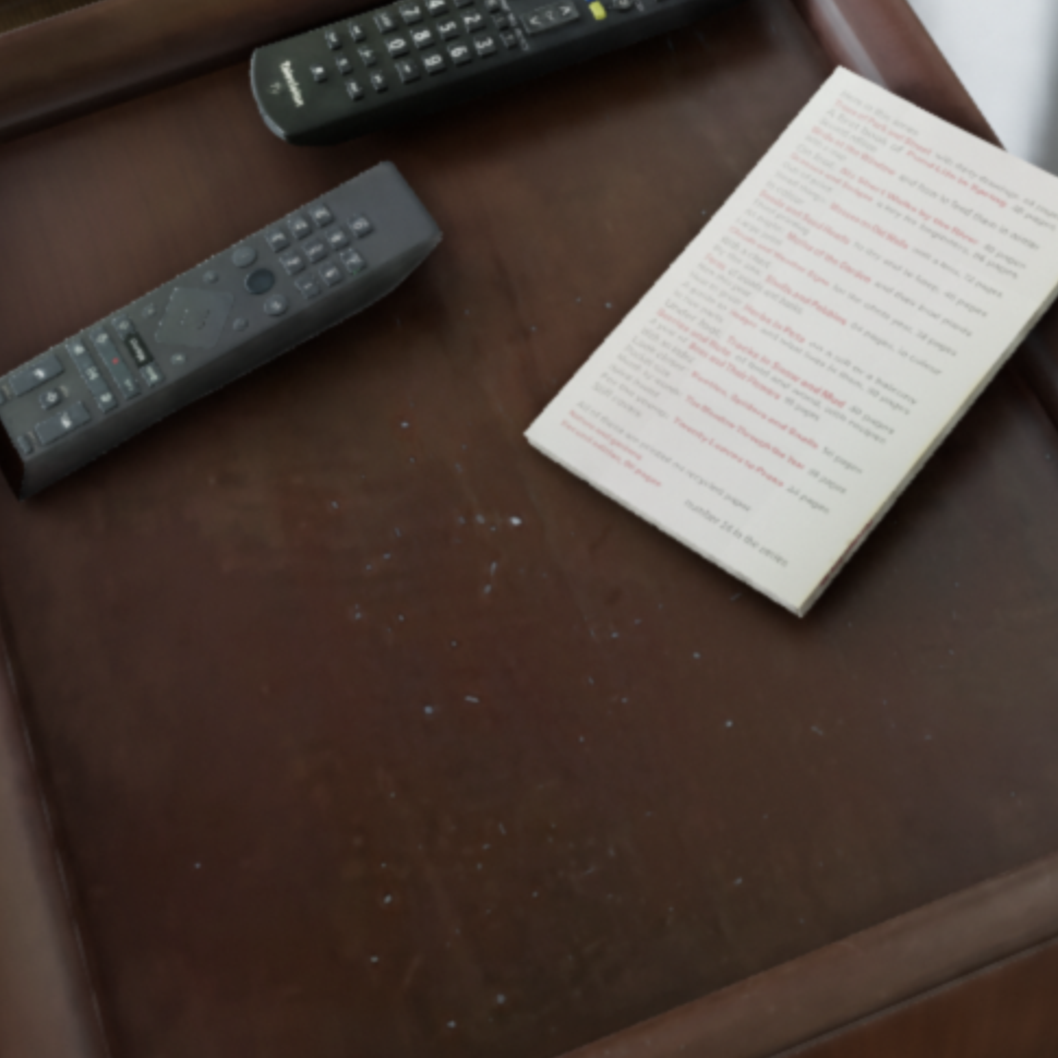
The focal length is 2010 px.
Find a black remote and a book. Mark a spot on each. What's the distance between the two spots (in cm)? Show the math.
Black remote: pixel (598, 5), depth ≈ 79.1 cm
Book: pixel (686, 409), depth ≈ 70.7 cm
Offset across the image ≈ 17.0 cm
Depth offset = 79.1 − 70.7 = 8.4 cm
Straight-line distance = √(offset across the image² + depth offset²) = √(17.0² + 8.4²) = 19.0 cm
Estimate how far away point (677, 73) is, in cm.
80.5
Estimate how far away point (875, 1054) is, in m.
0.744
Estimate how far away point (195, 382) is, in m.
0.726
